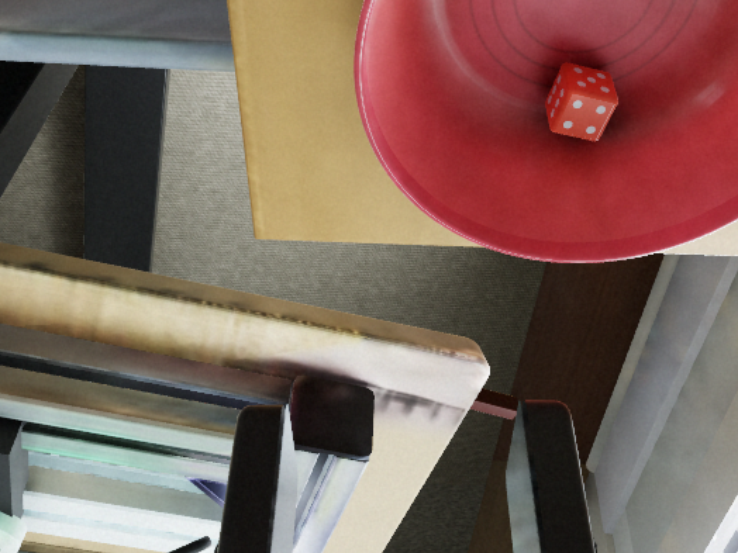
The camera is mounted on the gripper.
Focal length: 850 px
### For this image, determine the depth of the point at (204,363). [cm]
40.4 centimetres

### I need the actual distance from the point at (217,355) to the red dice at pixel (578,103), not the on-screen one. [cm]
23.1 centimetres

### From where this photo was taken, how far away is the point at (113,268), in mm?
394 millimetres

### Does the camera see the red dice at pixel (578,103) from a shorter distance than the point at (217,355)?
Yes

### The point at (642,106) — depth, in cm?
25.3 centimetres

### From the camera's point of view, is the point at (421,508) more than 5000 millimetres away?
No

